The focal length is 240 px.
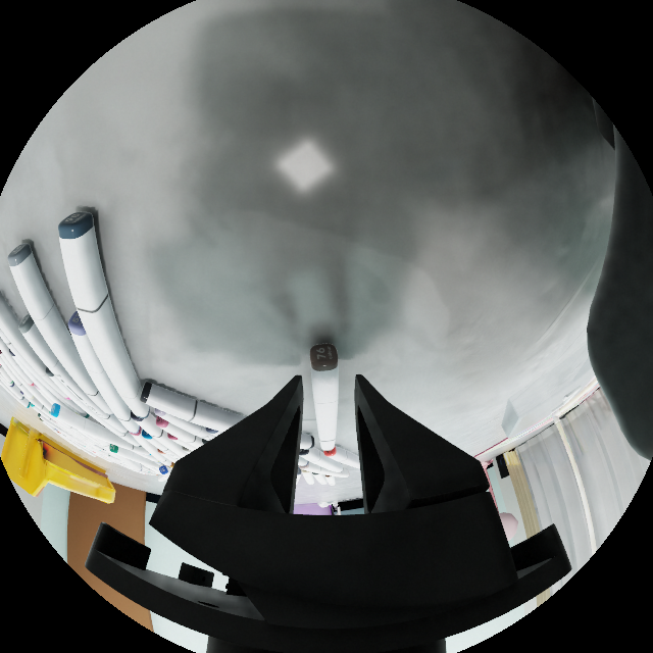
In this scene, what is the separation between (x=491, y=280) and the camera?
0.327 feet

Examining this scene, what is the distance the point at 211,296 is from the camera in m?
0.09

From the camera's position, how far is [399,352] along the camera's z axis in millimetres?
132

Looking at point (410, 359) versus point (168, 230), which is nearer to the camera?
point (168, 230)

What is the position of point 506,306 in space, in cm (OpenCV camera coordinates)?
(10.7, -1.2, 11.6)

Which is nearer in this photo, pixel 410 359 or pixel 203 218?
pixel 203 218

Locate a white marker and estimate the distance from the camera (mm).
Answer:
(328, 372), 111 mm

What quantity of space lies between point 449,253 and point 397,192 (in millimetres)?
36

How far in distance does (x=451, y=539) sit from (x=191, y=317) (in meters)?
0.11

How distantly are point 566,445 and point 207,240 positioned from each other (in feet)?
3.49

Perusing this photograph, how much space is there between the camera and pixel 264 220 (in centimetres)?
7.1

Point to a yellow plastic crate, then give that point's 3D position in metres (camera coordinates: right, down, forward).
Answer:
(109, 491), at (-0.802, 0.610, 0.483)

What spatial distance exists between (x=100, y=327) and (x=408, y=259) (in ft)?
0.44

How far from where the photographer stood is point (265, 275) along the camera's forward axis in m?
0.09

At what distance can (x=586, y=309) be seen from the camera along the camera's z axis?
13.6cm

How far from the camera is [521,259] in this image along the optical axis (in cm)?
9.1

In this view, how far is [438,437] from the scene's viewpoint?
0.175 feet

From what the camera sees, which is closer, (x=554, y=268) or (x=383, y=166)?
(x=383, y=166)

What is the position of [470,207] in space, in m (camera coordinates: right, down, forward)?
(0.054, -0.045, 0.072)
